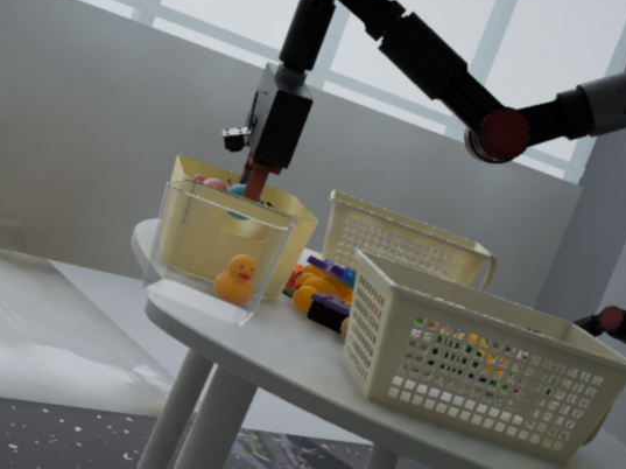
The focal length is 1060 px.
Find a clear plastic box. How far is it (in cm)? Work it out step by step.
Location: (220, 237)
Edges: (155, 230), (271, 276)
Size in the image = sqrt((271 - 155)^2 + (276 - 230)^2) = 125 px
Physical size: about 12.1 cm
Depth = focal length * physical size / size in the image = 1060 * 12.1 / 125 = 102.6 cm
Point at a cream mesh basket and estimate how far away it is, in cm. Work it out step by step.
Location: (562, 445)
Edges: (348, 319), (609, 409)
Size in the image = sqrt((609 - 348)^2 + (409 - 319)^2) = 276 px
Physical size: about 24.2 cm
Depth = focal length * physical size / size in the image = 1060 * 24.2 / 276 = 92.9 cm
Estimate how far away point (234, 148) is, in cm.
129.9
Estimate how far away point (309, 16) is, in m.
1.232
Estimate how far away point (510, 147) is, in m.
1.247
